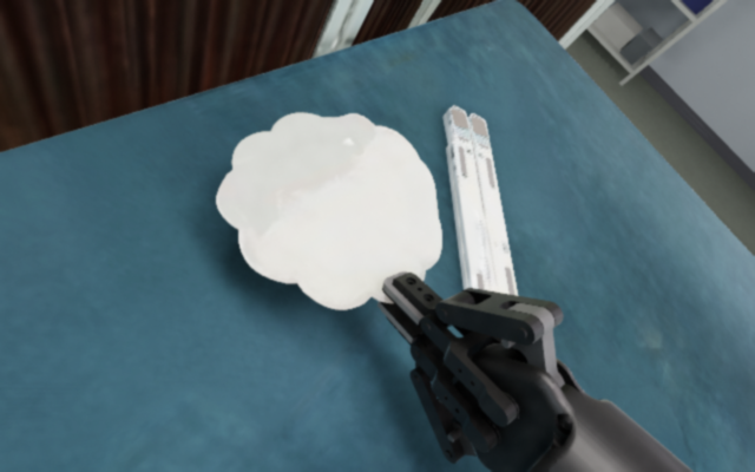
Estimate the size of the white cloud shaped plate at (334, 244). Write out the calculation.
Physical size: about 15.7 cm
Edge pixels: (232, 156), (438, 257)
Size in the image = sqrt((438 - 232)^2 + (257 - 156)^2) = 229 px
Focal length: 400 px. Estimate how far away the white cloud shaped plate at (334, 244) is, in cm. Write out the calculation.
Distance from the camera = focal length * physical size / size in the image = 400 * 15.7 / 229 = 27.4 cm
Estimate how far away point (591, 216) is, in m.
0.565
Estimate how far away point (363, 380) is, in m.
0.313
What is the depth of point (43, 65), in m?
0.339
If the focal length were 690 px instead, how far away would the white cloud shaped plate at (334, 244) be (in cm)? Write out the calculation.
Distance from the camera = focal length * physical size / size in the image = 690 * 15.7 / 229 = 47.3 cm
